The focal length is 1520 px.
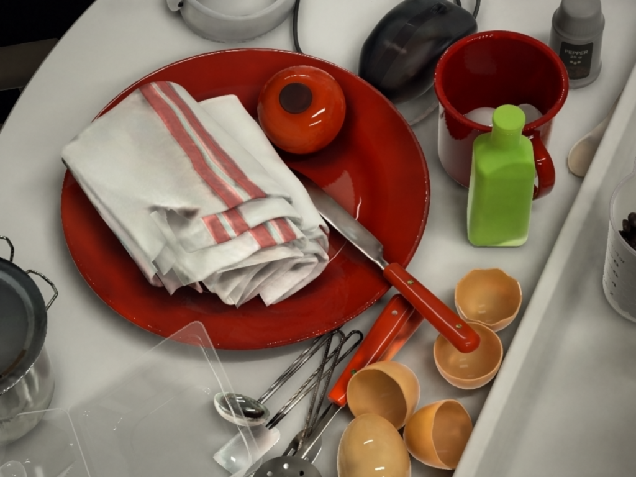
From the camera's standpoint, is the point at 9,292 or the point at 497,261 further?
the point at 497,261

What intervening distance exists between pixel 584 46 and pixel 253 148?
0.254 m

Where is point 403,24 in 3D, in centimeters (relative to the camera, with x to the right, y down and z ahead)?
(6.3, -15.8, 112.3)

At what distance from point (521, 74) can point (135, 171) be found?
0.939 feet

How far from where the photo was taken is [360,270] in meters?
1.032

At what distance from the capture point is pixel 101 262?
103.8 centimetres

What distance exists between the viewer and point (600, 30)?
110.1 centimetres

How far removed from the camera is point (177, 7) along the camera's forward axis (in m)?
1.170

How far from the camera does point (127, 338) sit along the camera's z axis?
1.027 m

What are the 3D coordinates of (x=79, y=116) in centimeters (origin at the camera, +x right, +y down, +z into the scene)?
(-17.8, -9.1, 113.4)

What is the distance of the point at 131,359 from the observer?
1018mm

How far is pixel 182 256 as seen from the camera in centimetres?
97.7

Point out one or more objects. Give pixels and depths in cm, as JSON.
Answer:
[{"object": "striped towel", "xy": [180, 208], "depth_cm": 99.1}, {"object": "red knife", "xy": [449, 325], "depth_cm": 97.2}, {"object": "green bottle", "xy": [495, 205], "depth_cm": 102.0}, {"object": "red spoon", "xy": [387, 317], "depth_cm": 100.4}, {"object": "eggshell", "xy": [479, 299], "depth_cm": 103.0}]

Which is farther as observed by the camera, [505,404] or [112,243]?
[112,243]

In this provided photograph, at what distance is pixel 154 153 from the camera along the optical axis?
1.022 meters

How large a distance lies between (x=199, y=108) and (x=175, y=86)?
2.4 centimetres

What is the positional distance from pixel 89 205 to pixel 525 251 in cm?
30.7

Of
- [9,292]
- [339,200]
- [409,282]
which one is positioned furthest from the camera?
[339,200]
